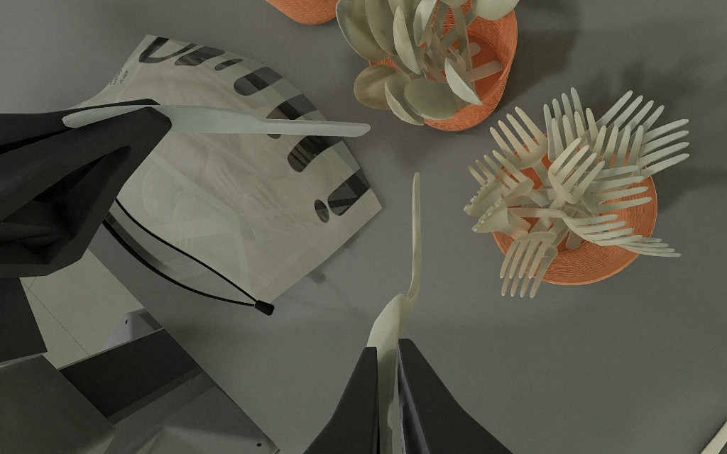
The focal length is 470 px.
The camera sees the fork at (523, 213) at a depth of 343 millimetres.
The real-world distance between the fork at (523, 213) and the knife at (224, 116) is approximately 237 millimetres.
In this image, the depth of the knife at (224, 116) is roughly 182 millimetres.
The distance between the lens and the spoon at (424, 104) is 291 millimetres.
